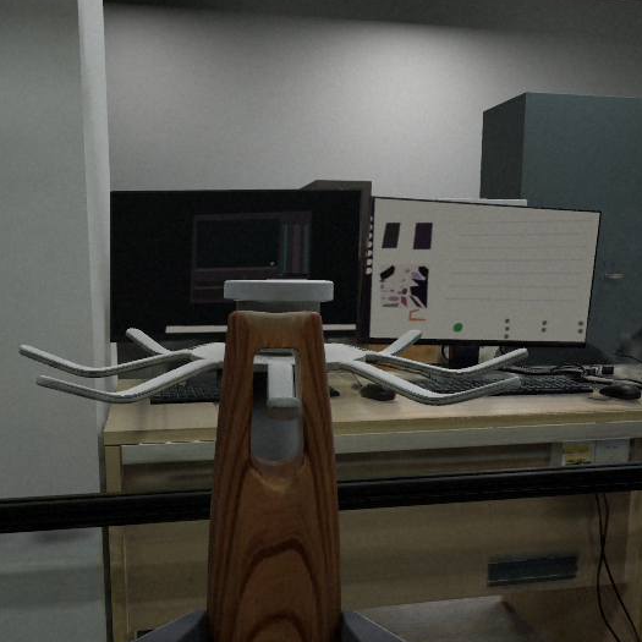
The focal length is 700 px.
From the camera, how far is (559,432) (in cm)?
146.3

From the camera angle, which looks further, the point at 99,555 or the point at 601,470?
the point at 99,555

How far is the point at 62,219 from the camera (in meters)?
1.21

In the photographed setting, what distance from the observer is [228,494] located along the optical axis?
0.12 meters

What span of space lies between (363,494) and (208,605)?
989mm

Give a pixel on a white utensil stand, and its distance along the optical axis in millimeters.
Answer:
[215, 356], 152 millimeters

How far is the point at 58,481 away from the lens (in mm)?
1233

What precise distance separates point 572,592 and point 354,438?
87.4cm

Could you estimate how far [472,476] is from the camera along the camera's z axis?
1114 mm

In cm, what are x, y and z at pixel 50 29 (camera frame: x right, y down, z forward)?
(-44.6, -47.7, 118.1)

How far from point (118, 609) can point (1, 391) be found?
469 mm

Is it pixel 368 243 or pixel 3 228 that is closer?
pixel 3 228

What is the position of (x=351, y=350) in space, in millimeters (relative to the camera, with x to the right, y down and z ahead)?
(7, 7, 167)

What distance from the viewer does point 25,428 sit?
1214mm

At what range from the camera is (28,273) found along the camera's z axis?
1198mm

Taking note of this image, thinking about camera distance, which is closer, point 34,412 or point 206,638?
point 206,638

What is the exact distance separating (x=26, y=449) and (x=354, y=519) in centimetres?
66.2

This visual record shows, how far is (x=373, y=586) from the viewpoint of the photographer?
1.46 metres
